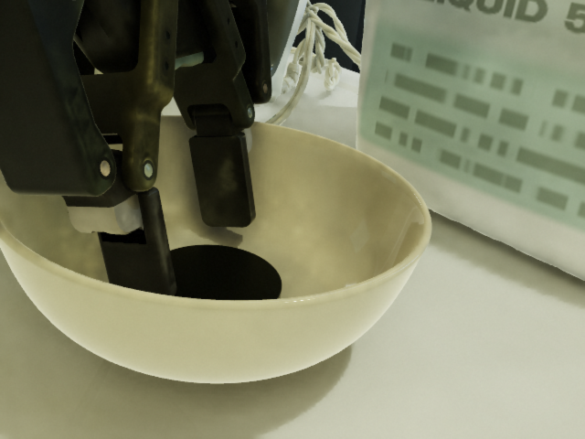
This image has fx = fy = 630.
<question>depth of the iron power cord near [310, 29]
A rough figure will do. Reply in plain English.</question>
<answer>I'd say 19 in.</answer>
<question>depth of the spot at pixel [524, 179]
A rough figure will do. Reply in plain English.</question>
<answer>I'd say 11 in.</answer>
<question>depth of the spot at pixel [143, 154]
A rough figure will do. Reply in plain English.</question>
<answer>I'd say 7 in.</answer>
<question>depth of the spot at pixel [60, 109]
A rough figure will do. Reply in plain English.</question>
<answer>I'd say 6 in.</answer>
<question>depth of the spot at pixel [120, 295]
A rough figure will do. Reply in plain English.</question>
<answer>I'd say 6 in.</answer>
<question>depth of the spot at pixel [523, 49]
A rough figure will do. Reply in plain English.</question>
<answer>I'd say 11 in.</answer>
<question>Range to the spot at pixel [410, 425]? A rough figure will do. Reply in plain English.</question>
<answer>The depth is 8 in.</answer>
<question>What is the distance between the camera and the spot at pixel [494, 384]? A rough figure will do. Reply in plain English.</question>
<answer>About 9 in from the camera.</answer>
